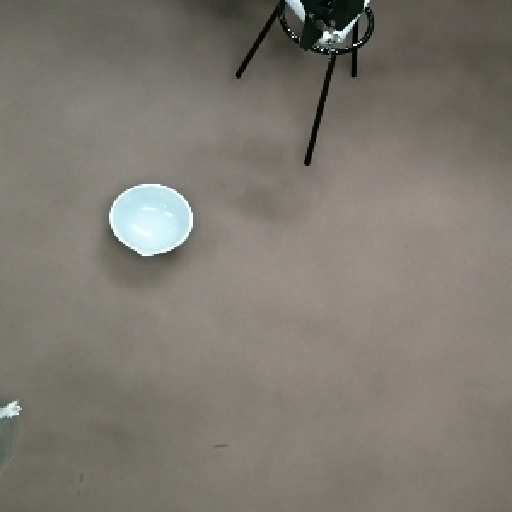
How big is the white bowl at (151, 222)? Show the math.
Actual span: about 6.3 cm
Opposite edges: (124, 192), (178, 245)
Span in the image = sqrt((178 - 124)^2 + (245 - 192)^2) = 76 px
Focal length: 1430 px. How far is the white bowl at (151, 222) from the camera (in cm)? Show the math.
Depth = focal length * actual span / span in the image = 1430 * 6.3 / 76 = 118.5 cm
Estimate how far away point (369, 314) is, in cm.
119.3
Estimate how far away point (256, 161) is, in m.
1.255
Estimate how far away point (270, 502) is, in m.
1.081
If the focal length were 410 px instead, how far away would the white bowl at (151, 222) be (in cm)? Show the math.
Depth = focal length * actual span / span in the image = 410 * 6.3 / 76 = 34.0 cm
